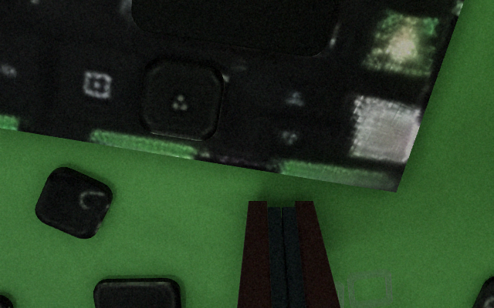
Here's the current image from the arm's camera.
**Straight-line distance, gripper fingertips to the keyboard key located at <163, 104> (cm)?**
roughly 4.3 cm

